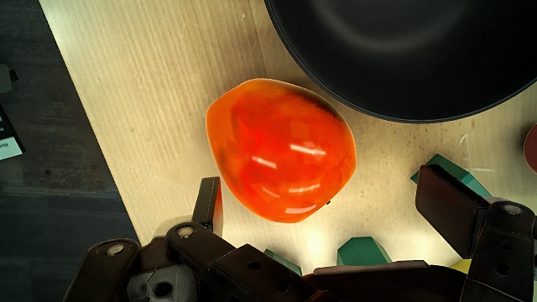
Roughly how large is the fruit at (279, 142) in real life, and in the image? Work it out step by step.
Physical span ≈ 8.0 cm
Endpoints: (241, 83), (321, 207)
Span in the image = √((321 − 241)² + (207 − 83)²) = 148 px
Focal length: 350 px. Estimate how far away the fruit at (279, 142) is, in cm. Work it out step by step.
Depth = focal length × physical span ÷ span in the image = 350 × 8.0 ÷ 148 = 18.9 cm
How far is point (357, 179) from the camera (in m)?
0.259
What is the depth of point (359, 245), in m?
0.262
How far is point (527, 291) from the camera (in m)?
0.073
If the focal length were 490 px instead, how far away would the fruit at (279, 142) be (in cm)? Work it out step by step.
Depth = focal length × physical span ÷ span in the image = 490 × 8.0 ÷ 148 = 26.5 cm
